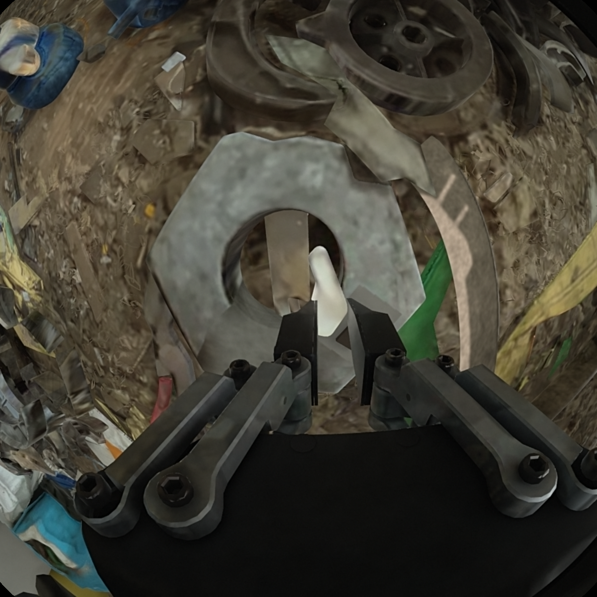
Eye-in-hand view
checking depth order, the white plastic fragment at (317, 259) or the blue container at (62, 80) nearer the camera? white plastic fragment
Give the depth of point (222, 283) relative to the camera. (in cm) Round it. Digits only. 17
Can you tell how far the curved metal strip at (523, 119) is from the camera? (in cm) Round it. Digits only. 13
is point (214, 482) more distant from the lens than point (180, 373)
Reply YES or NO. NO
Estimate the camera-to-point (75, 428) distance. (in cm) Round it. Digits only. 24
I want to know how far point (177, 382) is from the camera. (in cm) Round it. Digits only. 22
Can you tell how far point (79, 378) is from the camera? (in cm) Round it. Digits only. 24
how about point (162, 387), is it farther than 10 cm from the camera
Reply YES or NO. YES
